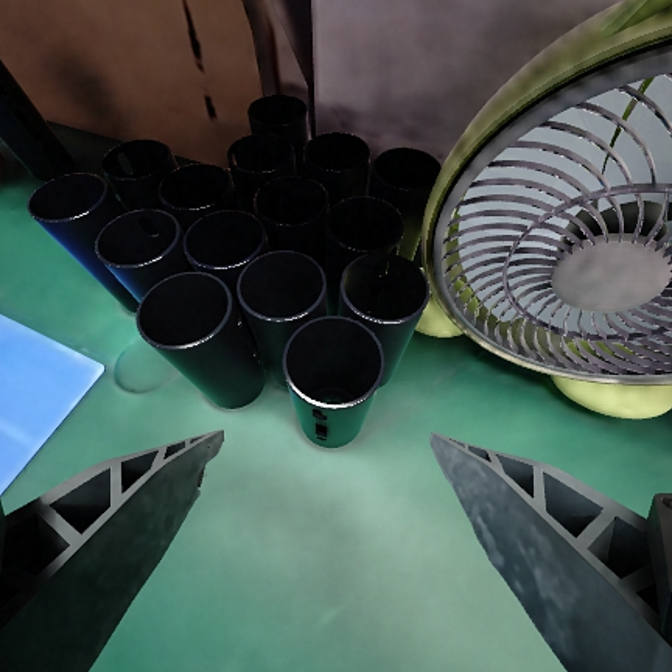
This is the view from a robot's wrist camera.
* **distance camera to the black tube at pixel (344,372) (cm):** 23.0
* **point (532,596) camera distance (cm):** 6.4
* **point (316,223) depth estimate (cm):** 20.9
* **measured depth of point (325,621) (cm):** 19.2
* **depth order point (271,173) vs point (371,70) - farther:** point (371,70)
